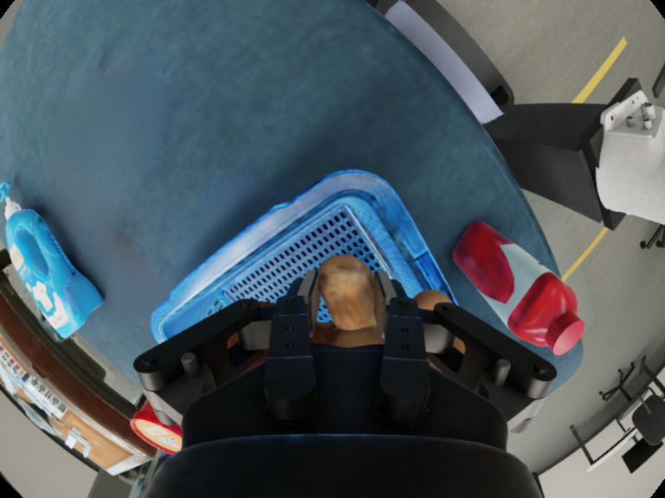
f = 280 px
Is the gap between the camera and the red white juice bottle near [493, 271] smaller than 16 cm? Answer yes or no.

No

Of the blue detergent pump bottle near [58, 304] and the blue basket near [345, 196], which lies nearer to the camera?

The blue basket

what depth is pixel [309, 352] at
Give it in cm. No need to be exact.

7 cm

